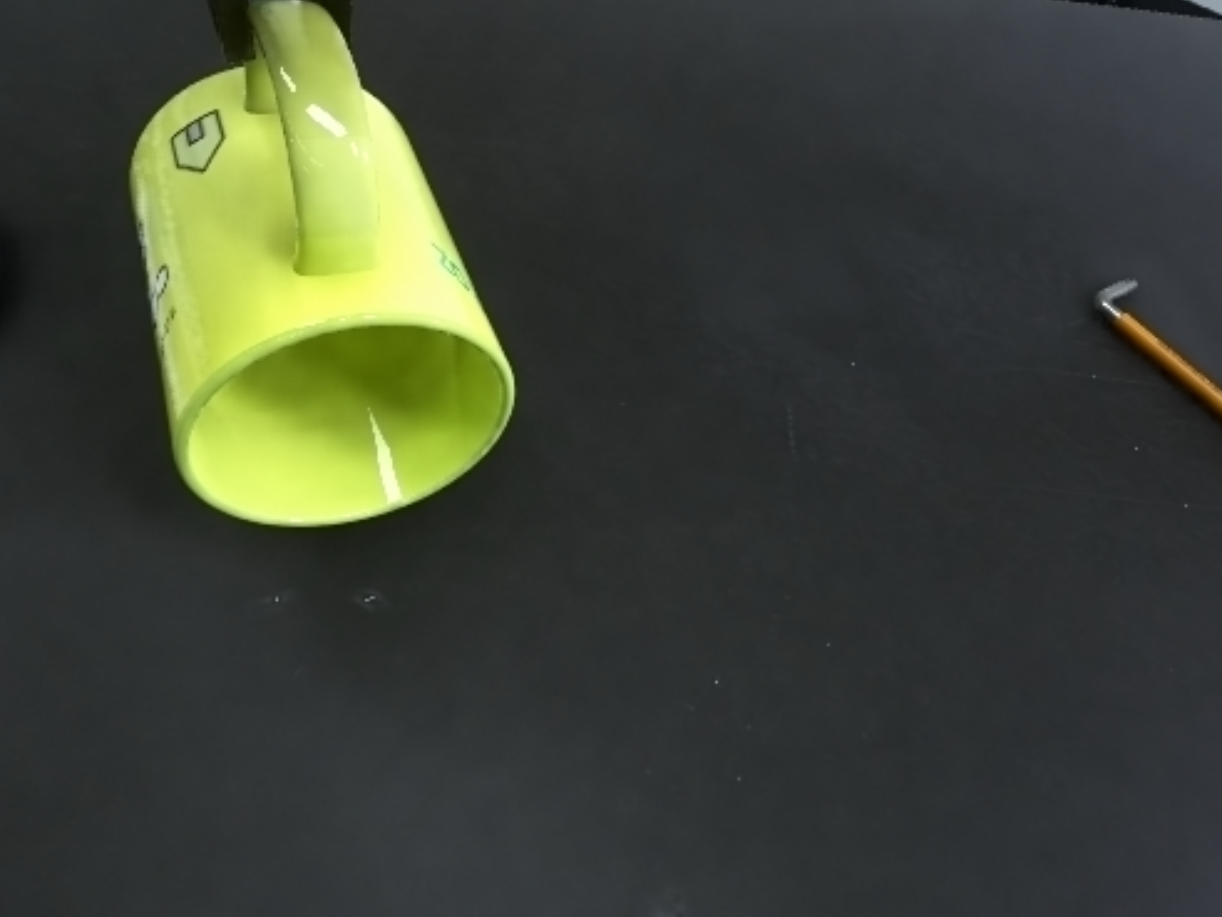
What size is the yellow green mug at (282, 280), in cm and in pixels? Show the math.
True size ~ 12.3 cm
Edge pixels: (195, 84), (385, 511)
Apparent size = sqrt((385 - 195)**2 + (511 - 84)**2) = 467 px
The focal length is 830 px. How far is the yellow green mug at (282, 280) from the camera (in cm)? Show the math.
Distance = focal length * true size / apparent size = 830 * 12.3 / 467 = 21.9 cm
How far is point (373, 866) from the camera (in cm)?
22.2
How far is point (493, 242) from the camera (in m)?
0.368
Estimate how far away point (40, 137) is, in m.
0.362
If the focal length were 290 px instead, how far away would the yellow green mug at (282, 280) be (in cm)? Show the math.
Distance = focal length * true size / apparent size = 290 * 12.3 / 467 = 7.6 cm
